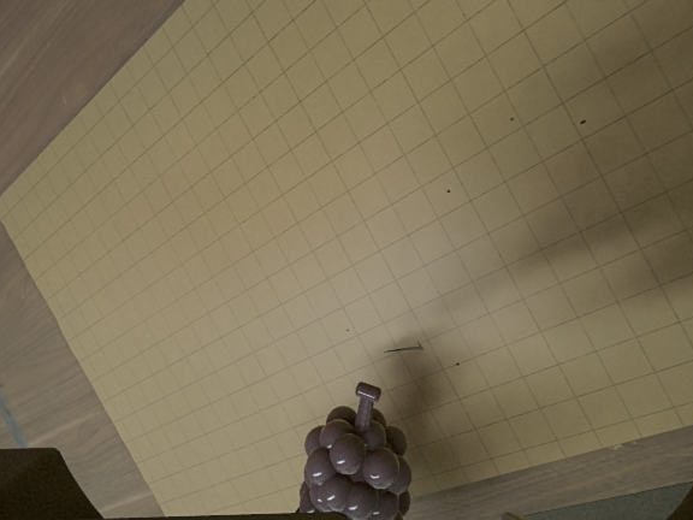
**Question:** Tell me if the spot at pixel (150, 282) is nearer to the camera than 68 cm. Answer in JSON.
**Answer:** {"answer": true}

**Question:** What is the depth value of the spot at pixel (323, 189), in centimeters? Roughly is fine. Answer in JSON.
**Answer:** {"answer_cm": 31}

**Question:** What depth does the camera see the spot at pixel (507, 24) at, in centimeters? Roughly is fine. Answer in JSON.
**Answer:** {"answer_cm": 24}

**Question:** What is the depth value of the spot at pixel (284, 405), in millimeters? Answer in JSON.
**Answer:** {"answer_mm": 363}

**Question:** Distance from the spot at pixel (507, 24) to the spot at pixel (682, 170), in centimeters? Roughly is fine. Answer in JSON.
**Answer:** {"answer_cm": 14}

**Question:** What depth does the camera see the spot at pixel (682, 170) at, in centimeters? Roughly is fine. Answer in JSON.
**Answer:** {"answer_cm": 21}

